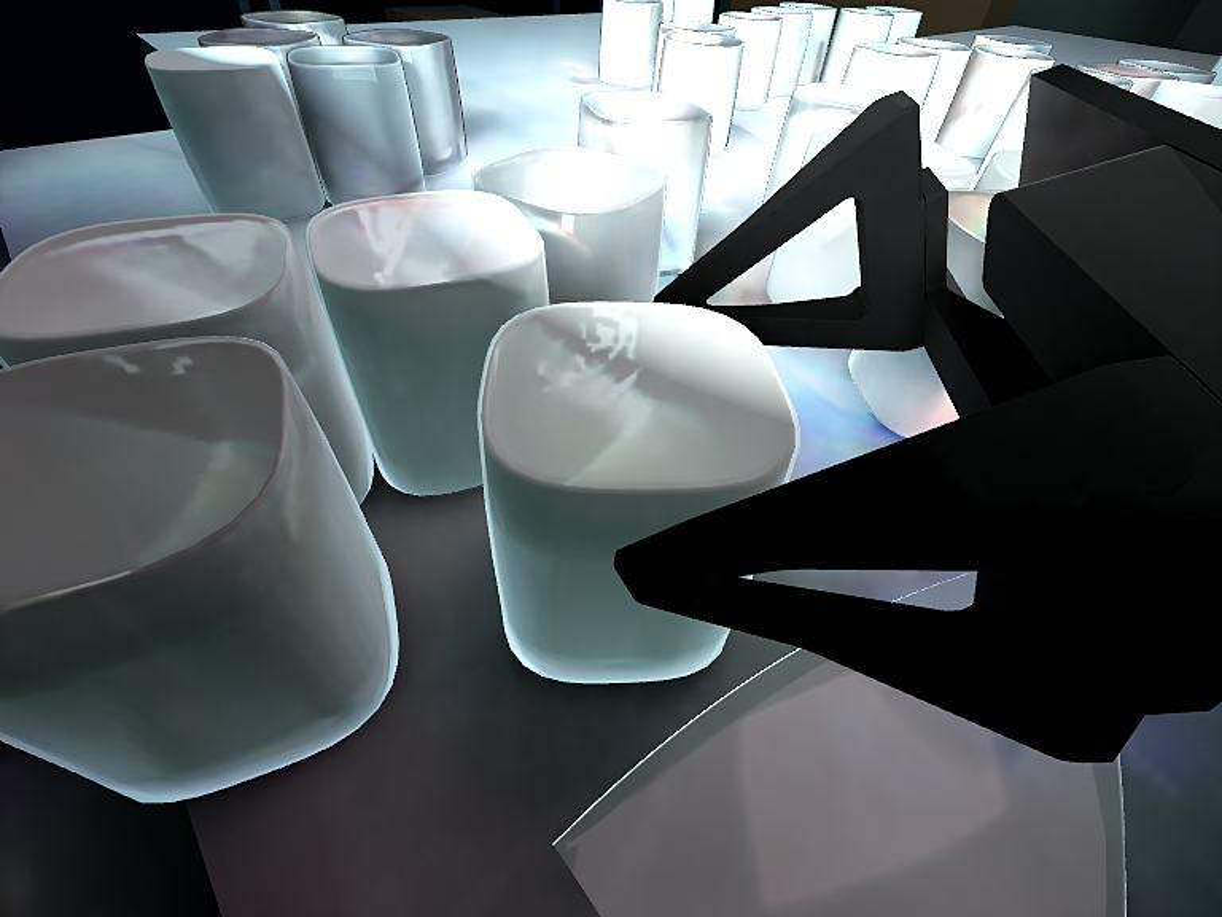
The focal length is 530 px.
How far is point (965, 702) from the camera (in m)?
0.087
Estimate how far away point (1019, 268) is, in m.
0.087
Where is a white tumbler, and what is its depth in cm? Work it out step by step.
Pixel: (241, 110)
Edges: (183, 151), (295, 110)
Apparent size = sqrt((295 - 183)^2 + (151 - 110)^2) = 119 px
True size ≈ 7.3 cm
Depth = focal length * true size / apparent size = 530 * 7.3 / 119 = 32.5 cm
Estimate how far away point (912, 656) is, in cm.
9.0
